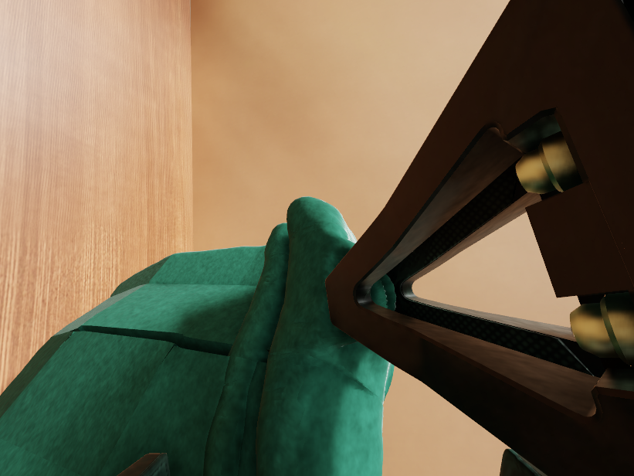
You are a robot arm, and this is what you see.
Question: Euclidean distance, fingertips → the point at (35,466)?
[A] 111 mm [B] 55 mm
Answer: [A] 111 mm

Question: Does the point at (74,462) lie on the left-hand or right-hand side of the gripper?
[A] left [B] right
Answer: [A] left

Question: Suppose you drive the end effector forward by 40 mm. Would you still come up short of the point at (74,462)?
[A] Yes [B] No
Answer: [B] No

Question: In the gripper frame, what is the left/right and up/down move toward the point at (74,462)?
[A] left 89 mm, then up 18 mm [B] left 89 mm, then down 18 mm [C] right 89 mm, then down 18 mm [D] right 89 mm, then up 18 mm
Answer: [B] left 89 mm, then down 18 mm

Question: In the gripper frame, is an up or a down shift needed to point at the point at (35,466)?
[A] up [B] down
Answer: [B] down

